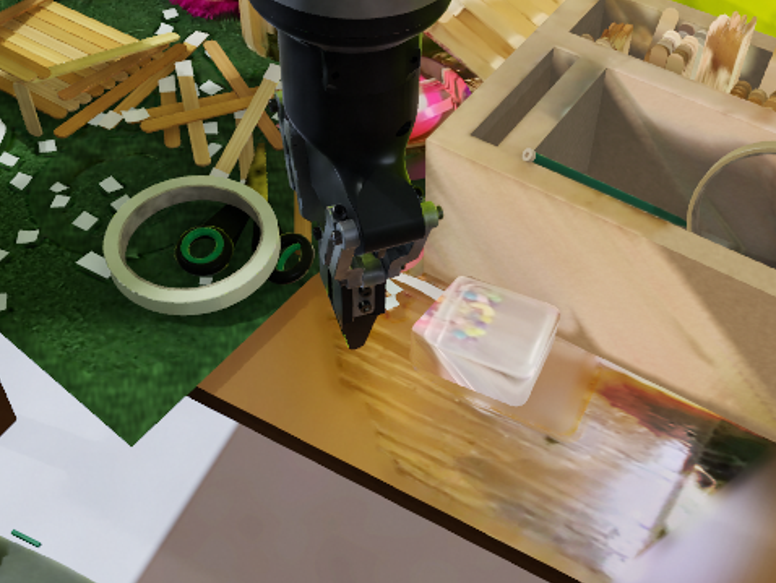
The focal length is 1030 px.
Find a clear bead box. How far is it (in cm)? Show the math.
Pixel: (460, 332)
Edges: (425, 312), (545, 360)
Apparent size = √((545 - 425)² + (360 - 312)²) = 129 px
Actual size ≈ 6.9 cm
Distance from the camera = focal length · actual size / apparent size = 1030 · 6.9 / 129 = 55.1 cm
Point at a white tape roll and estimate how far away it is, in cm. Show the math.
Pixel: (268, 244)
Edges: (103, 245), (280, 245)
Apparent size = 280 - 103 = 177 px
Actual size ≈ 9.8 cm
Distance from the camera = focal length · actual size / apparent size = 1030 · 9.8 / 177 = 57.0 cm
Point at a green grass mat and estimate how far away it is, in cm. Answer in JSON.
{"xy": [77, 335], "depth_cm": 54.7}
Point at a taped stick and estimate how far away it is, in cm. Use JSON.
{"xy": [237, 146], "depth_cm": 64.0}
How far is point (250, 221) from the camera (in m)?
0.608
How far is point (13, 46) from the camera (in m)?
0.680
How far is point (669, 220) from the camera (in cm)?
60.2
